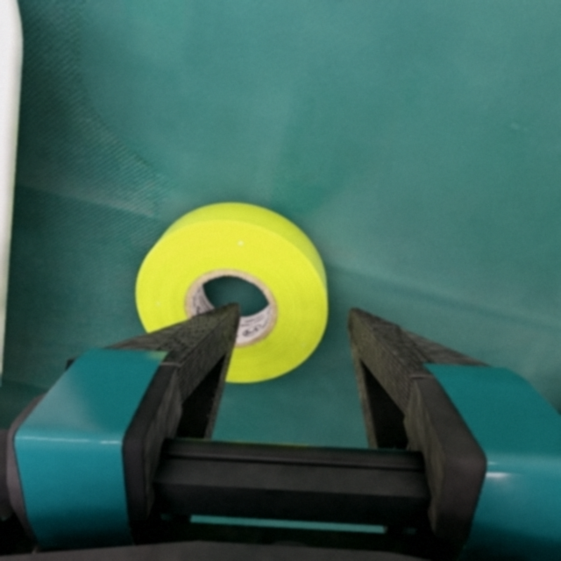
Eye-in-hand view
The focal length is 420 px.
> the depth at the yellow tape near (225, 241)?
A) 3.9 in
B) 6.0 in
B
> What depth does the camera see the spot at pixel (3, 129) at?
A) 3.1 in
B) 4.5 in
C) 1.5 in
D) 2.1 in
B
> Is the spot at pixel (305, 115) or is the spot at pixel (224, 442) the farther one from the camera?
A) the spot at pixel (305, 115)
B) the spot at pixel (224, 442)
A
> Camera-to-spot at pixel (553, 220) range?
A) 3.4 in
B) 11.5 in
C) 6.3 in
C
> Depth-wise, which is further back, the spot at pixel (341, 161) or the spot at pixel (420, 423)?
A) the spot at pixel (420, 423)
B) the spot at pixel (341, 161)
B
